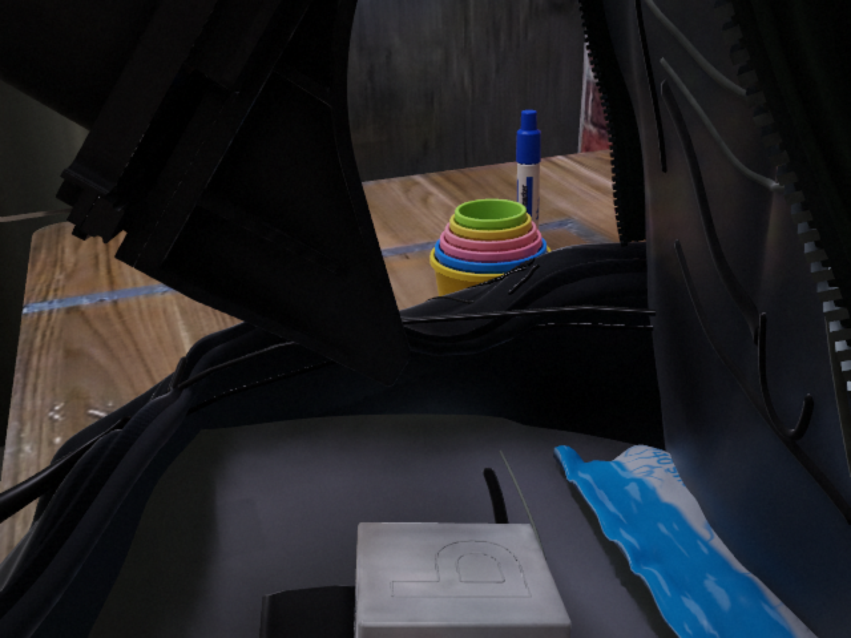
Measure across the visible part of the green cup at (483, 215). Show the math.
Real size: about 4.9 cm
Endpoints: (454, 215), (526, 215)
Size in the image = 526 - 454 = 72 px
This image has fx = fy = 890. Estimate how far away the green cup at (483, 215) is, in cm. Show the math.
Distance = focal length * real size / size in the image = 890 * 4.9 / 72 = 60.6 cm
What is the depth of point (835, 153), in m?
0.10
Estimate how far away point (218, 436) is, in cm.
39.3
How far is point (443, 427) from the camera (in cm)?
40.1
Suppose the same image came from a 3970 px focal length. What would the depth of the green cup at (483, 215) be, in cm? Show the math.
Distance = focal length * real size / size in the image = 3970 * 4.9 / 72 = 270.2 cm
